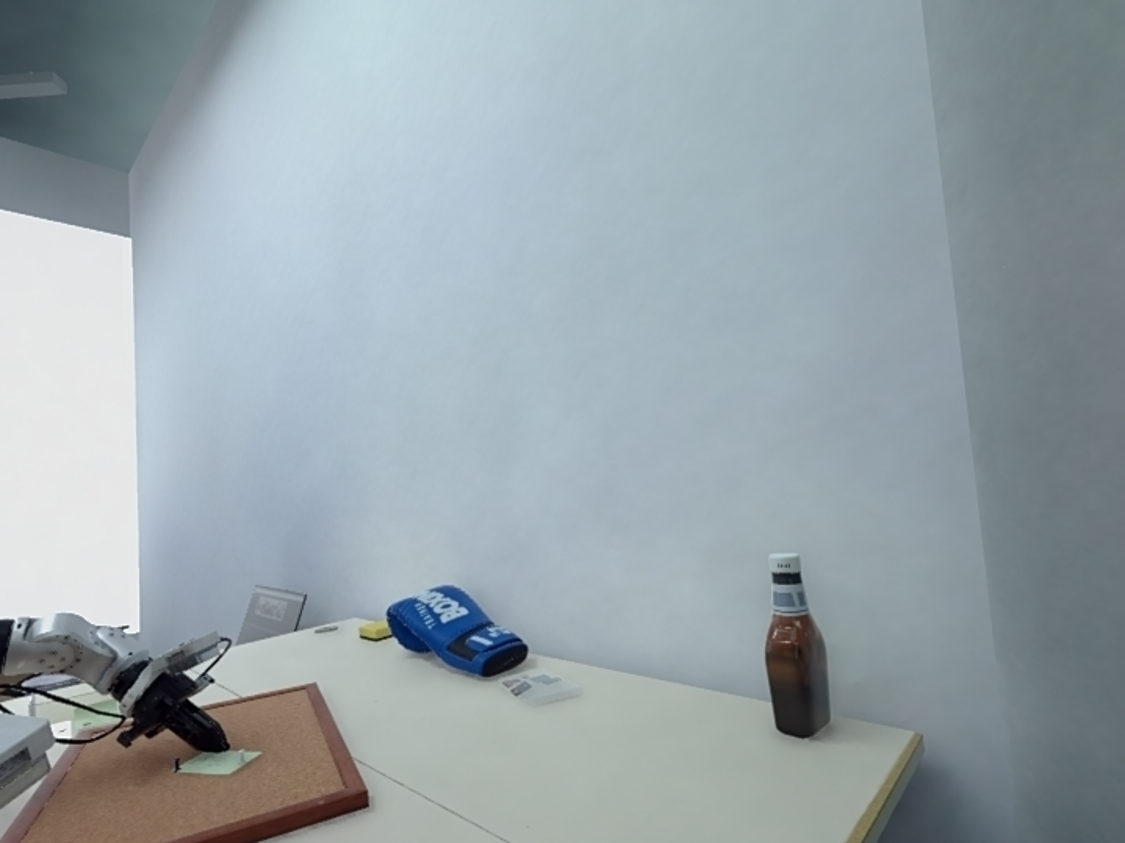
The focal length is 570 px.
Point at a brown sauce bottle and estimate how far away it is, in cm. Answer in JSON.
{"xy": [798, 667], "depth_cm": 60.2}
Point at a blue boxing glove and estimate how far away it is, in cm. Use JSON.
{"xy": [474, 638], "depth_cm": 93.2}
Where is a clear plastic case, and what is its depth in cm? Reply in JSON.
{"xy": [551, 687], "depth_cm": 79.9}
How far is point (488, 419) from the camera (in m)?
1.10
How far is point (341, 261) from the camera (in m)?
1.51
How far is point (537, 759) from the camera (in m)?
0.61
